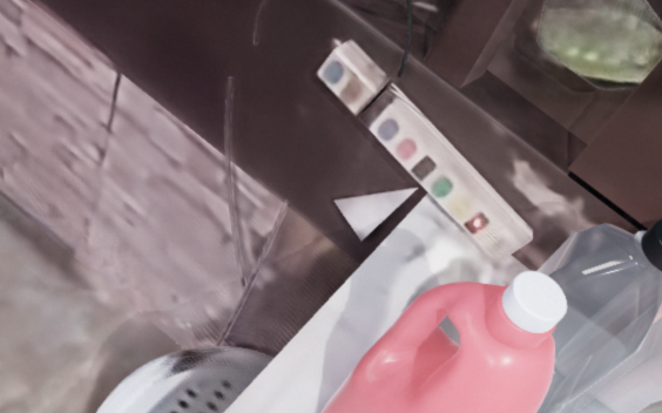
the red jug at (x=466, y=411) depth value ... 50.6 cm.
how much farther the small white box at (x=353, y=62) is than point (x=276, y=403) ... 14.8 cm.
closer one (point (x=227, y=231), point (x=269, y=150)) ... Point (x=269, y=150).
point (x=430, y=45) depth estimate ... 81.8 cm.
